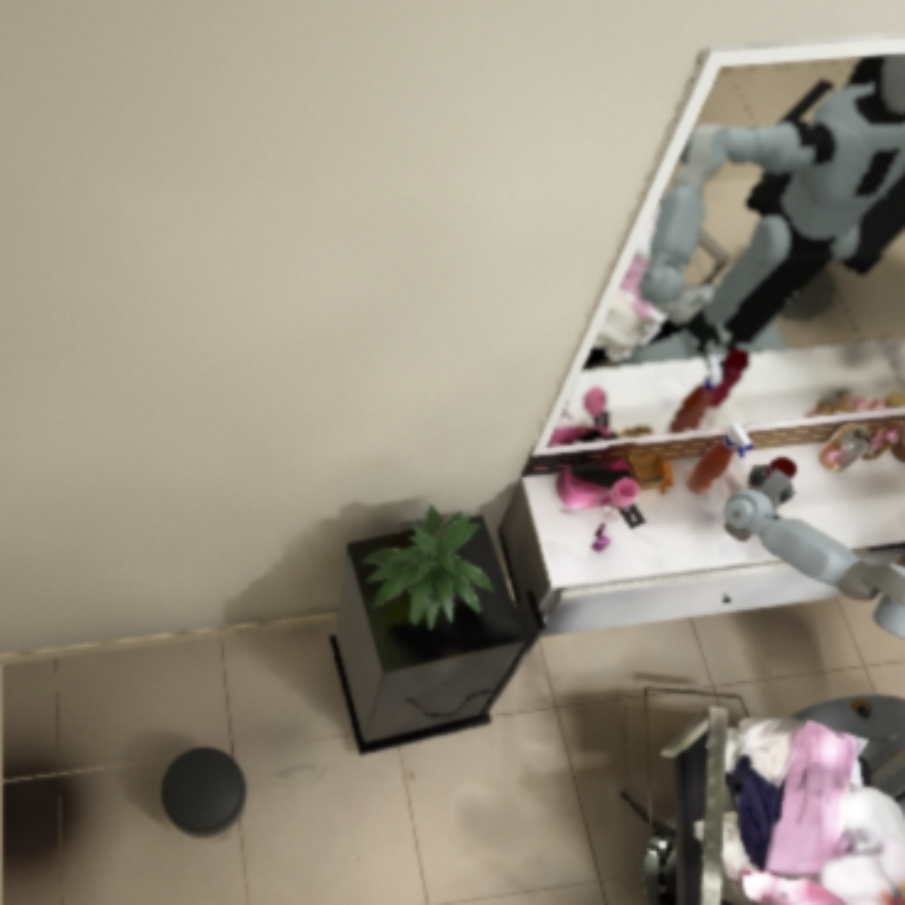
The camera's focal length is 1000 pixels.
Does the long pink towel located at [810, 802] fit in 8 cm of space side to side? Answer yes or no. no
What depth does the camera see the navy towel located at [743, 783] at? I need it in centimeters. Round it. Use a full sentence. The distance between the camera and the navy towel located at [743, 783] comes out to 245 cm.
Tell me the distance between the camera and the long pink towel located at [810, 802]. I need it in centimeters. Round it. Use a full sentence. The long pink towel located at [810, 802] has a depth from the camera of 238 cm.
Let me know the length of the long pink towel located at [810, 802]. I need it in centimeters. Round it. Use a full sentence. Based on the photo, the length of the long pink towel located at [810, 802] is estimated at 38 cm.
